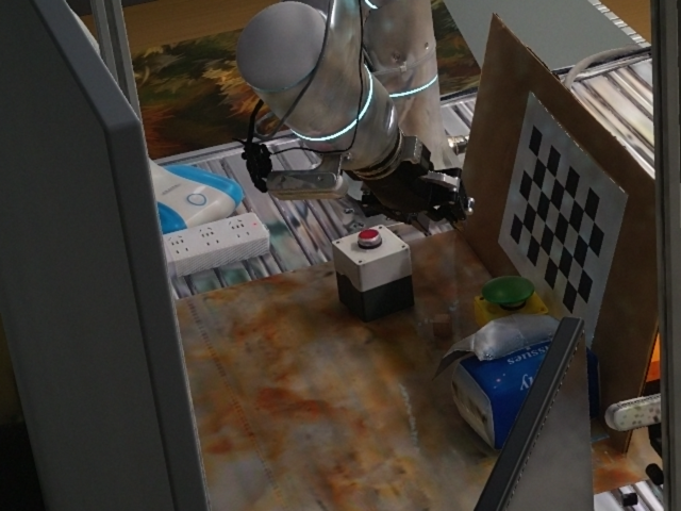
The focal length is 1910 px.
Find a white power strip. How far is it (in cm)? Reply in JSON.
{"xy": [223, 242], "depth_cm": 250.8}
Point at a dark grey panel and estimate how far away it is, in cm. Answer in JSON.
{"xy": [551, 428], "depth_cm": 140.8}
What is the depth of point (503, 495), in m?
1.302
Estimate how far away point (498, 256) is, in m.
2.396
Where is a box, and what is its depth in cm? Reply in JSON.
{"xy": [371, 270], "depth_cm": 232.1}
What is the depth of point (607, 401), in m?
2.100
